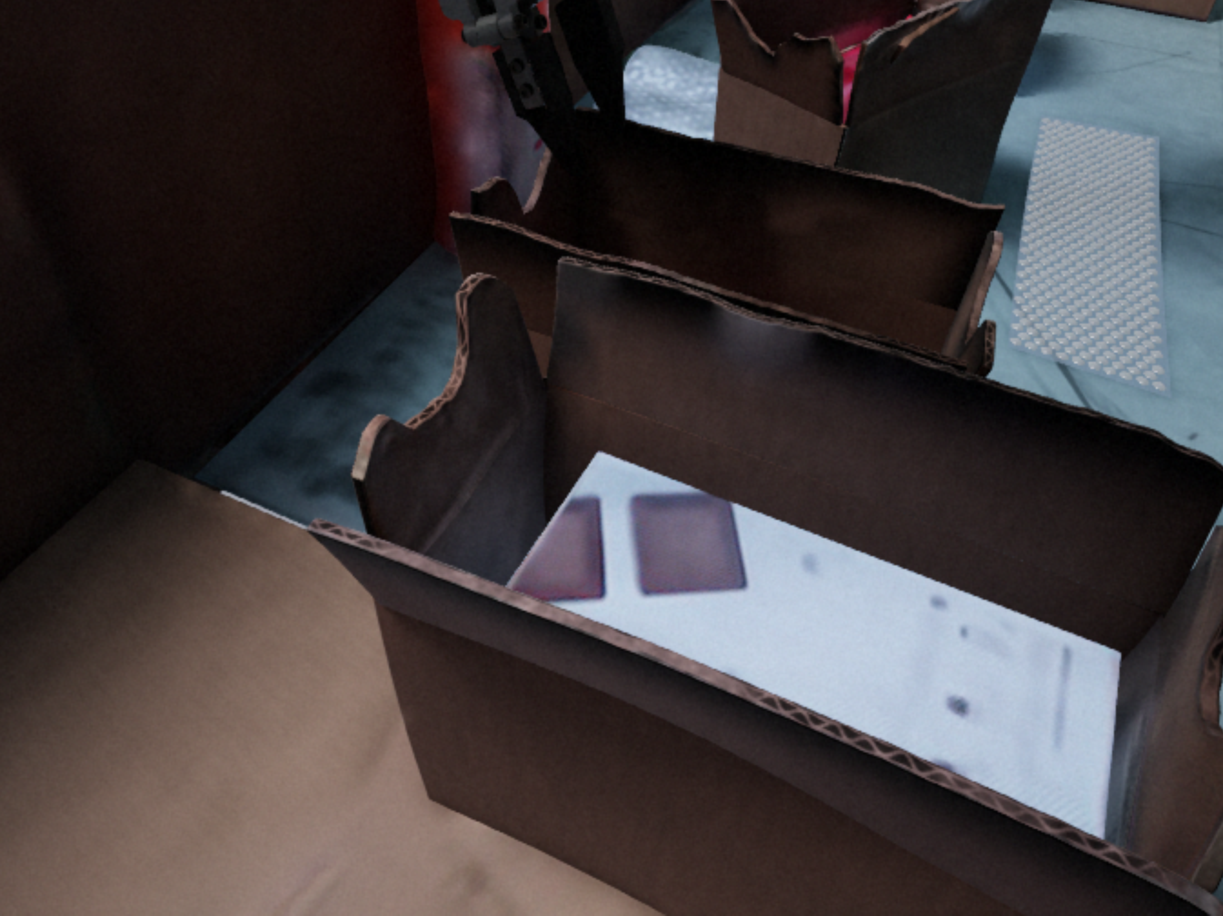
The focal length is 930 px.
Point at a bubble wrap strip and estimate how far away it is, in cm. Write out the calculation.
Location: (1109, 217)
Edge pixels: (1019, 245), (1160, 263)
Size in pixels = √((1160 - 1019)² + (263 - 245)²) = 142 px
Physical size ≈ 10.6 cm
Distance = focal length × physical size / size in pixels = 930 × 10.6 / 142 = 69.4 cm
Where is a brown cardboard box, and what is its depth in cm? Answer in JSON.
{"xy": [925, 79], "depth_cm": 59.2}
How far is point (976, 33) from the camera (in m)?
0.61
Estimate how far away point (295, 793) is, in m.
0.37
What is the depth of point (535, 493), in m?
0.37
